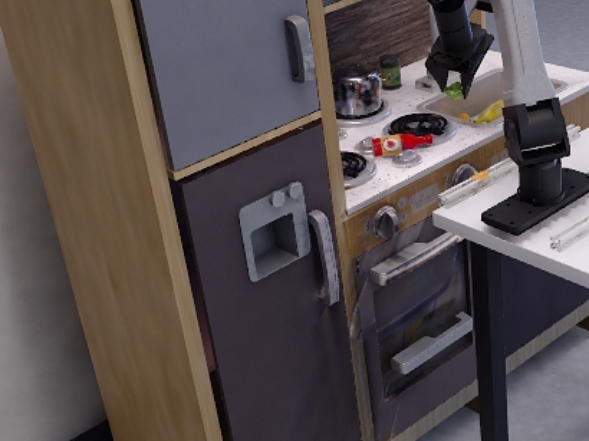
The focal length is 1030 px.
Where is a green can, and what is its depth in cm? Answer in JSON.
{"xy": [390, 65], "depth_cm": 203.2}
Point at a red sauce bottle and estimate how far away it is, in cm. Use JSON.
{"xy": [388, 148], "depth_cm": 176.3}
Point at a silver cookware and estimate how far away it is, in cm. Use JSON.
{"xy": [342, 73], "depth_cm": 189.2}
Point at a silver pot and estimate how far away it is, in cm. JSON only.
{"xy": [368, 91], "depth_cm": 188.7}
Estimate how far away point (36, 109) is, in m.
1.575
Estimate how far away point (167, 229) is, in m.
1.421
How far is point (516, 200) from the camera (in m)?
1.522
